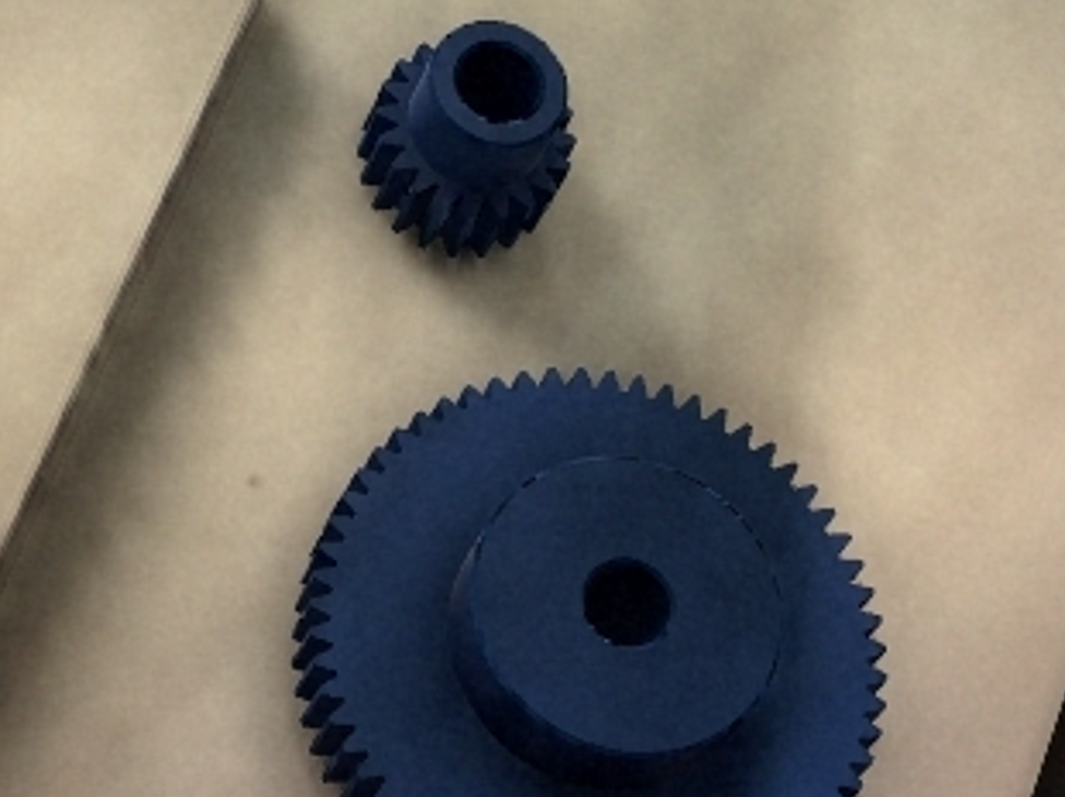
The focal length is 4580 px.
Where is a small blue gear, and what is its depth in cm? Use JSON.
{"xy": [451, 146], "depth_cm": 49.1}
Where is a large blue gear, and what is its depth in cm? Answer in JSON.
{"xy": [575, 743], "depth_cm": 46.3}
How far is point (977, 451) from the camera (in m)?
0.509
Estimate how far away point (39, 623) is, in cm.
47.7
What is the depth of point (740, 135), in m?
0.519
